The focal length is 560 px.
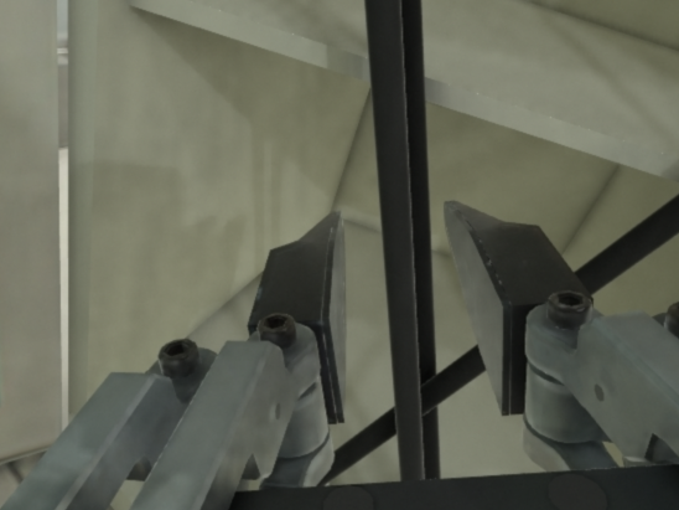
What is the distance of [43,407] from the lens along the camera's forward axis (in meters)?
0.305

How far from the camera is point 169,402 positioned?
6.3cm

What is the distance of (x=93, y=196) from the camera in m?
0.232

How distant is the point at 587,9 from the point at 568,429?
45.4cm

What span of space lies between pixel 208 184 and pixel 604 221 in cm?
35.3

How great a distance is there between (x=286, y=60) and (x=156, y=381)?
11.90 inches

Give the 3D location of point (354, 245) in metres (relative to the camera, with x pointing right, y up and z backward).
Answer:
(0.015, 0.010, -0.549)

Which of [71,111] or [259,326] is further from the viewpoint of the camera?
[71,111]

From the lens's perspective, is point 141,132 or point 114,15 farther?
point 141,132

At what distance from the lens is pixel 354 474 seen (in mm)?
345

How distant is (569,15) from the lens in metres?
0.446

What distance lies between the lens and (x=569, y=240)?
1.798ft

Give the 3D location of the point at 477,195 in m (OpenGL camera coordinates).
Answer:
(0.132, 0.057, -0.541)

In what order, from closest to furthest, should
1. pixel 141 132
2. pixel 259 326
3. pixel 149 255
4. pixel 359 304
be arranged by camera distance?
pixel 259 326
pixel 141 132
pixel 149 255
pixel 359 304

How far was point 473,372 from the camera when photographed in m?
0.229

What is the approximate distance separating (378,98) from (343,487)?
138 mm

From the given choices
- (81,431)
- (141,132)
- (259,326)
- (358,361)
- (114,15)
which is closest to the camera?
(81,431)

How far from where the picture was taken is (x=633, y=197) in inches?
18.01

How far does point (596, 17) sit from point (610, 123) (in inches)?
11.16

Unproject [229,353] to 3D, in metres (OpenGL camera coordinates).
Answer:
(-0.012, -0.011, -0.063)

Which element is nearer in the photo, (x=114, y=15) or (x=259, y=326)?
(x=259, y=326)

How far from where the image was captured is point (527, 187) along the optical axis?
52.8 centimetres

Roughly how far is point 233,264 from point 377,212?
0.206 meters
